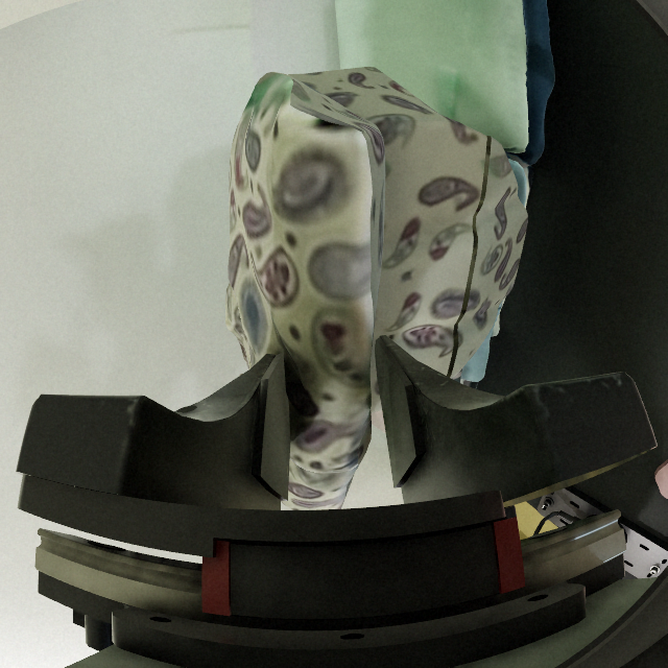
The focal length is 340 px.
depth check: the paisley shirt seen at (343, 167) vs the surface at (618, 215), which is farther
surface at (618, 215)
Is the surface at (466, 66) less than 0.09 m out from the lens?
no
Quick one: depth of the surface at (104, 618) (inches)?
0.9
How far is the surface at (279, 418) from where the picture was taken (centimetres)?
10.9
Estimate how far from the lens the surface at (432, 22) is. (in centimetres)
18.3
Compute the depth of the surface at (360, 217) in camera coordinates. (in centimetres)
7.5
